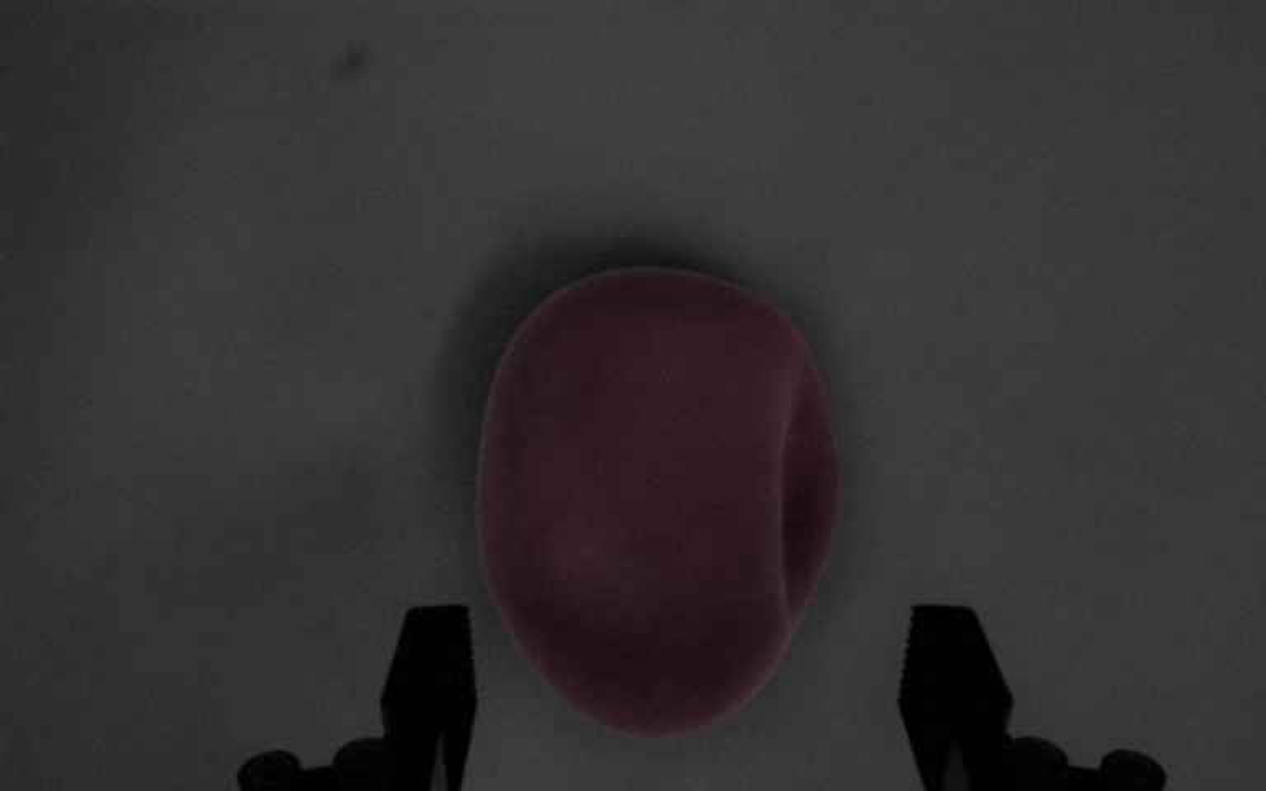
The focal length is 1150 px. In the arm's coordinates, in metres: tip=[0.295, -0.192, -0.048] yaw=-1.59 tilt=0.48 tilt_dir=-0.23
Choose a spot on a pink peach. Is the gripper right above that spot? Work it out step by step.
Pink peach: pixel (595, 416)
Spot straight below the gripper: (684, 660)
Error right in the image ~ -0.012 m
Error up in the image ~ 0.034 m
Image right, in the arm's axes = (cos(yaw), sin(yaw)) = (cos(-1.59), sin(-1.59)) = (-0.019, -1.000)
Image up, in the arm's axes = (-sin(yaw), cos(yaw)) = (1.000, -0.019)
Move = error right * image right + error up * image up = -0.012 * (-0.019, -1.000) + 0.034 * (1.000, -0.019) = (0.034, 0.011) m
Target = tip + move = (0.295, -0.192) + (0.034, 0.011) = (0.329, -0.181) m
Distance to move = sqrt(0.034**2 + 0.011**2) = 0.036 m
Lined up (within 0.02 m)? 0.036 >= 0.02, so no
